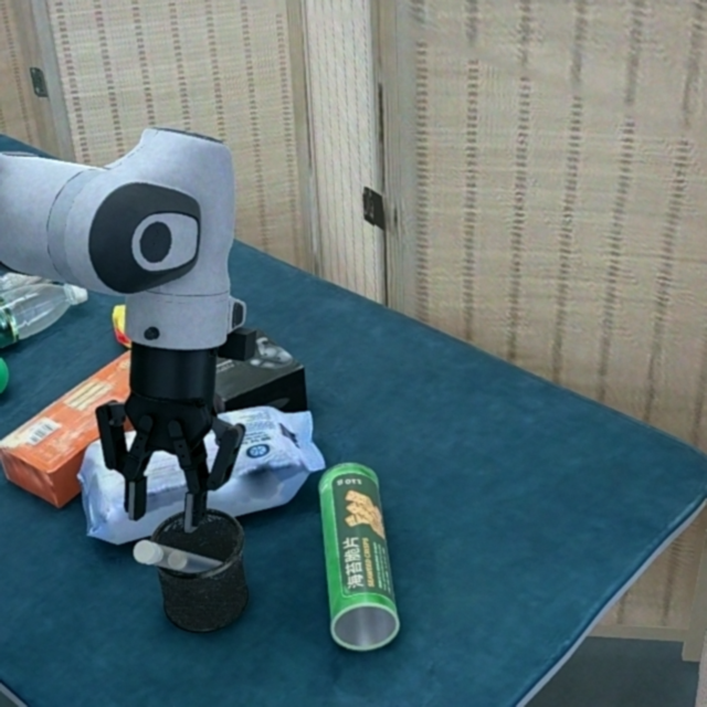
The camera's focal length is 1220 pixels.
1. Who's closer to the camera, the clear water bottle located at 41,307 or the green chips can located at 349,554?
The green chips can
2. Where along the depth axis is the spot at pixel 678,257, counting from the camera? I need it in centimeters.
159.9 cm
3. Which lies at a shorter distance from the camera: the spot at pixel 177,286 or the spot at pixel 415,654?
The spot at pixel 177,286
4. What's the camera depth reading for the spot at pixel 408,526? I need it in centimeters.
130.2 cm
